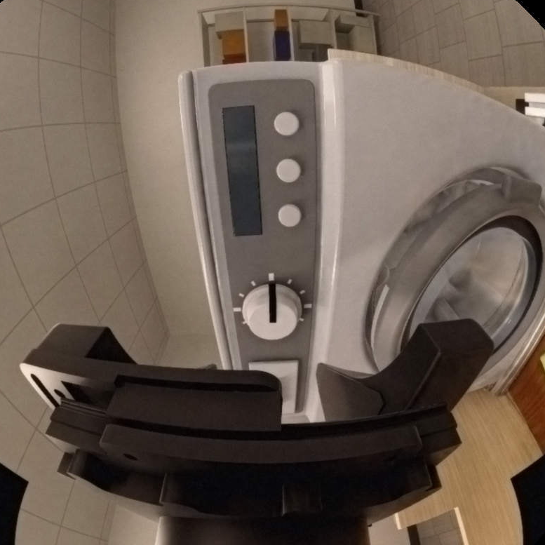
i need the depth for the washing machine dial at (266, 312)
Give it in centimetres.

19.7 centimetres

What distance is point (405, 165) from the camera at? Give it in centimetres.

15.0 centimetres

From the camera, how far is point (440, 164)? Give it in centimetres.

14.9 centimetres

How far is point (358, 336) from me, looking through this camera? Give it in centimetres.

22.0 centimetres

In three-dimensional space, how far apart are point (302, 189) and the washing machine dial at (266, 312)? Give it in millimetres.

94 millimetres

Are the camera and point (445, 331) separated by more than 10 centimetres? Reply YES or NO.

NO

